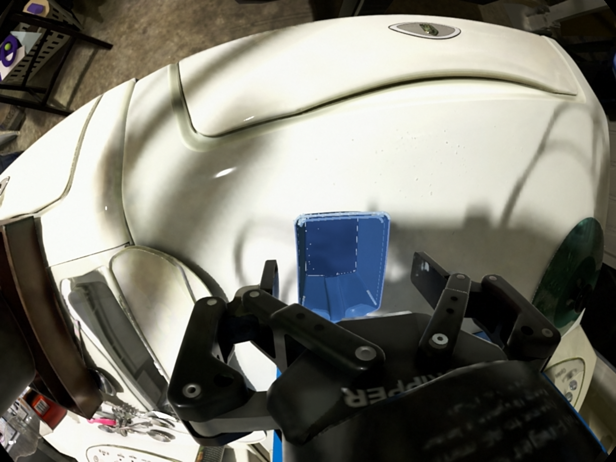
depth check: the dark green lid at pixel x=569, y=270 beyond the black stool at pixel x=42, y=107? No.
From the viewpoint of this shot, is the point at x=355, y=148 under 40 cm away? Yes.
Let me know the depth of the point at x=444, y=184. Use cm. About 19.9 cm.
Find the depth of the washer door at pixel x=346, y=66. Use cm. About 19.2 cm.
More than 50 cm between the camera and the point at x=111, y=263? No.
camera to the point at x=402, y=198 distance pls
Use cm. About 20.1 cm.
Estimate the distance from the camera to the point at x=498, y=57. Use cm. About 18.7 cm.
